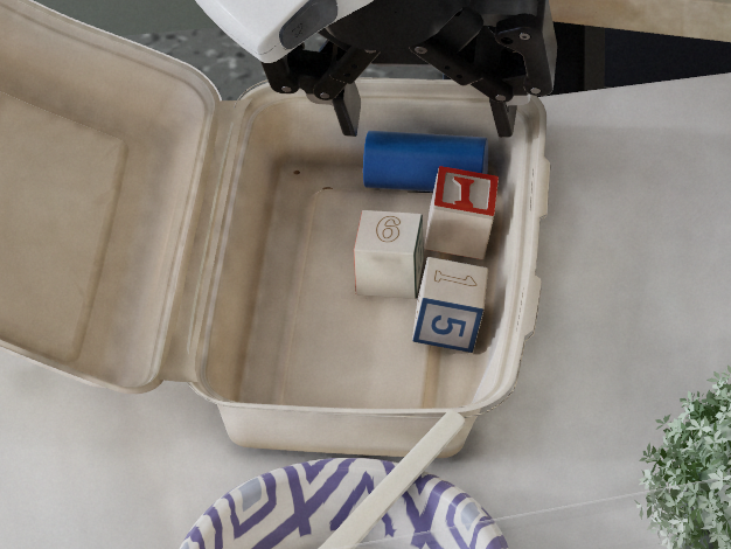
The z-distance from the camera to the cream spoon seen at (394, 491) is 169 centimetres.
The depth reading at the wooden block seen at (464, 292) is 179 centimetres.
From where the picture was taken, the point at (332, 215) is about 188 centimetres away.
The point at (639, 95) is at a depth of 195 centimetres.
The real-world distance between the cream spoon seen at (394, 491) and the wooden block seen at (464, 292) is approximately 14 centimetres.
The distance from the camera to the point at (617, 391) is 179 centimetres.
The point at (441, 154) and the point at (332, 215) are 6 centimetres apart.
